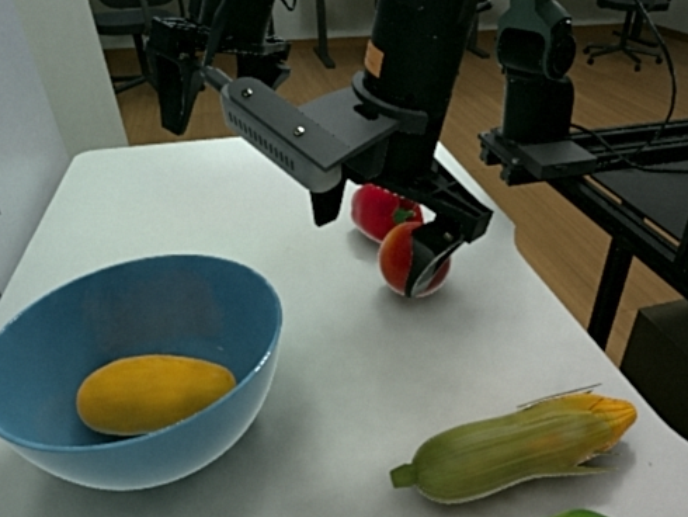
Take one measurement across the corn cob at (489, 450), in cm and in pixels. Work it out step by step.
Real size: about 19.2 cm
Endpoints: (389, 472), (635, 420)
Size in the image = sqrt((635 - 389)^2 + (472 - 420)^2) = 251 px
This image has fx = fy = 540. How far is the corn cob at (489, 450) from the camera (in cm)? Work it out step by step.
Distance from the camera = focal length * real size / size in the image = 540 * 19.2 / 251 = 41.3 cm
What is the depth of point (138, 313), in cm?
47.0
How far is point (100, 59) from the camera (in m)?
1.446
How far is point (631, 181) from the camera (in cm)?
77.4
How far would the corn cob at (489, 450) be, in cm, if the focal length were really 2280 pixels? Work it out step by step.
Distance from the camera = focal length * real size / size in the image = 2280 * 19.2 / 251 = 174.4 cm
